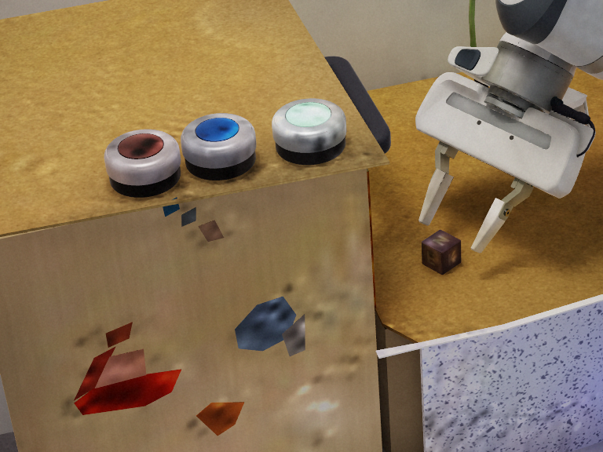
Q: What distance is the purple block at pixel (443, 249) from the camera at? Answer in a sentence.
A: The camera sees the purple block at pixel (443, 249) at a depth of 1.77 m.
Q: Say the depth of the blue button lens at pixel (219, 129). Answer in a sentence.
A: In camera coordinates, the blue button lens at pixel (219, 129) has a depth of 1.58 m.
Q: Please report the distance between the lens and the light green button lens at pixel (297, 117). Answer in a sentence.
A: The range from the camera to the light green button lens at pixel (297, 117) is 1.59 m.
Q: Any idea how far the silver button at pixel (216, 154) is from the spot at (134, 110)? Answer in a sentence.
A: The real-world distance between the silver button at pixel (216, 154) and the spot at (134, 110) is approximately 0.17 m.
